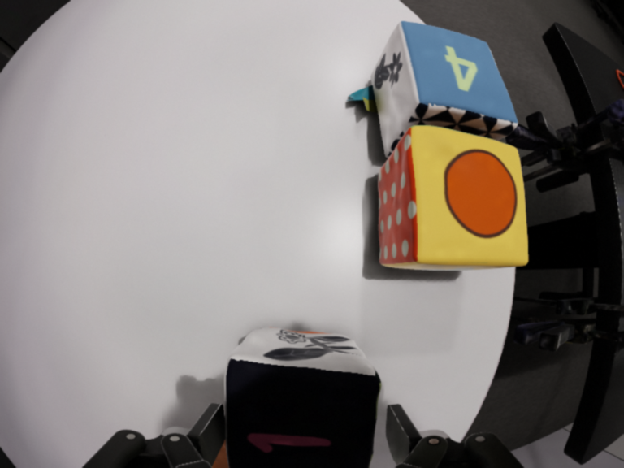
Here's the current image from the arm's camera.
Please estimate how far the spot at x=430, y=364 lies ahead of the gripper tips along its pointing axis. Answer in a sentence.
Answer: The forward distance from the fingertips along the gripper's pointing direction to the spot at x=430, y=364 is 5.7 centimetres.
Which side would I find the spot at x=605, y=197 on relative to my fingers, left or right? Answer in a sentence.
Answer: In this image, the spot at x=605, y=197 sits on the gripper's right.
Is the closest approach of the TCP's axis to the spot at x=430, y=364 within 4 centimetres? (Y/N)
Answer: N.
what's the side-to-side gap from the fingers to the spot at x=107, y=319
Answer in a sentence.
Answer: The sideways correction needed to align the end effector with the spot at x=107, y=319 is 17.9 centimetres to the left.
What's the along-axis gap between the gripper tips and the spot at x=107, y=319? Answer in a sentence.
Answer: The fingertips would come level with the spot at x=107, y=319 after a forward move of 5.5 centimetres.
